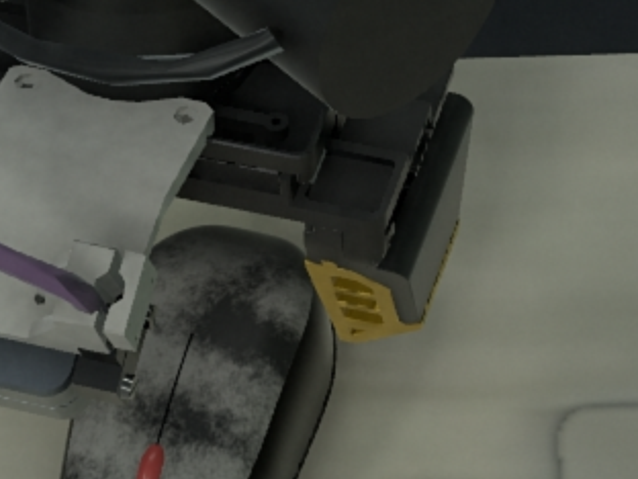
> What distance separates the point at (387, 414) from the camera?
The point at (387, 414) sits about 122 centimeters away.
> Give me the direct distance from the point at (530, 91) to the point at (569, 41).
About 93 centimeters.
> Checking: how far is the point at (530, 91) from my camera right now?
Around 128 centimeters.
